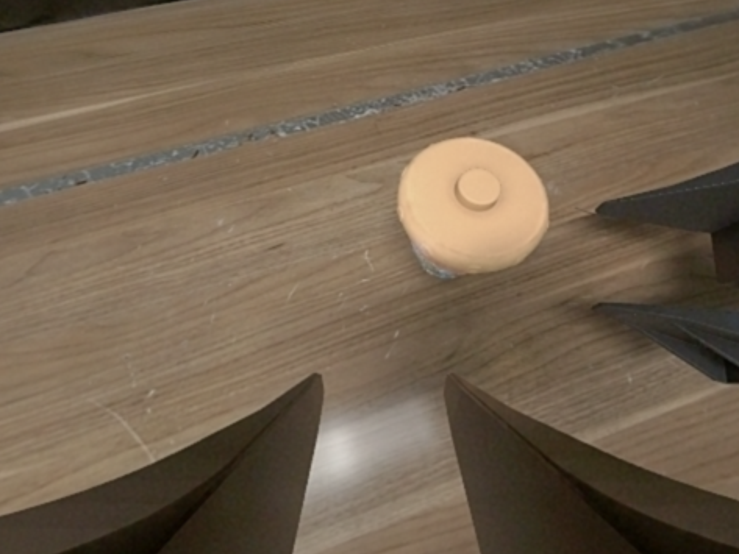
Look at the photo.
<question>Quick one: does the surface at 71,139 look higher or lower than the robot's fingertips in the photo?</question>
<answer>higher</answer>
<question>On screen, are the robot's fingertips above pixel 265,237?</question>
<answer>no</answer>
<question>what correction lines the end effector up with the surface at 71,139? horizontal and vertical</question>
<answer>333 millimetres to the left and 15 millimetres up</answer>
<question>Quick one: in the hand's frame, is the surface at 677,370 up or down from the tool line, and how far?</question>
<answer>122 millimetres down</answer>
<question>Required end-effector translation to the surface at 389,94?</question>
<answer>12 millimetres to the right, 53 millimetres up and 335 millimetres forward</answer>
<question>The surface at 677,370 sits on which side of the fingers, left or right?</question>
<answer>right</answer>
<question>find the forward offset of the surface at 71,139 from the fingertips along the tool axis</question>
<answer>roughly 278 millimetres</answer>
